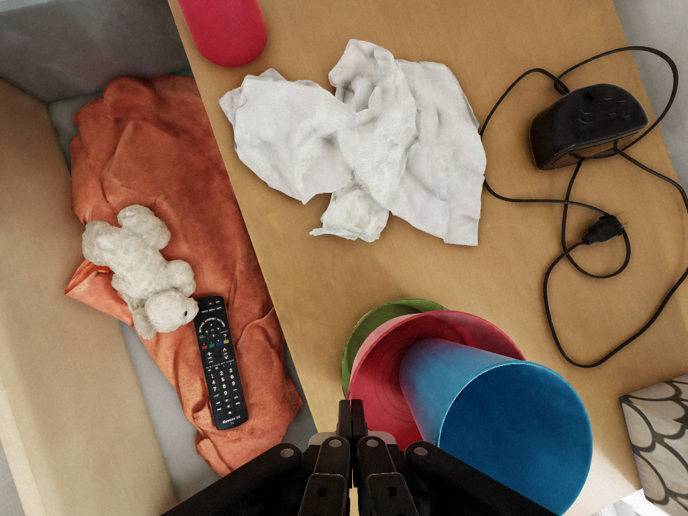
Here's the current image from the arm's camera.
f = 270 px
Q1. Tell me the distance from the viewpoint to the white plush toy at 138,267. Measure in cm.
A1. about 37 cm

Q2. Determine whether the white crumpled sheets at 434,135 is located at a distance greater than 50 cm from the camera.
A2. no

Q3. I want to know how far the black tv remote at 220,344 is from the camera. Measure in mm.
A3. about 441 mm

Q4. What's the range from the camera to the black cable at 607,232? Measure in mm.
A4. about 289 mm

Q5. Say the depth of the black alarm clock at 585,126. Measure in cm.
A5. about 26 cm

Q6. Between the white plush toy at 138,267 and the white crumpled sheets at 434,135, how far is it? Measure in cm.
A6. about 40 cm

